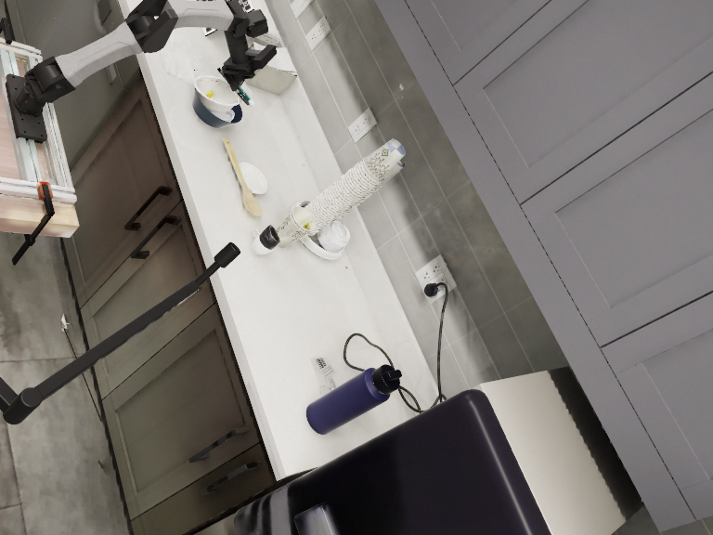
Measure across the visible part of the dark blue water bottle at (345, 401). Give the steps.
Real size ≈ 9.0 cm
Edge pixels: (336, 387), (355, 418)
Apparent size = √((355 − 336)² + (418 − 387)²) = 36 px
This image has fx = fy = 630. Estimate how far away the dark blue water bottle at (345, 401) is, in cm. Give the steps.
Depth = focal length × real size / apparent size = 630 × 9.0 / 36 = 157.5 cm
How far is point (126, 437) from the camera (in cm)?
198.5
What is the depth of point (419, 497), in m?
1.236
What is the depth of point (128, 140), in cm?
205.7
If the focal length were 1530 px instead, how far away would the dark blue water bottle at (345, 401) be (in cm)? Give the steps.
Depth = focal length × real size / apparent size = 1530 × 9.0 / 36 = 382.5 cm
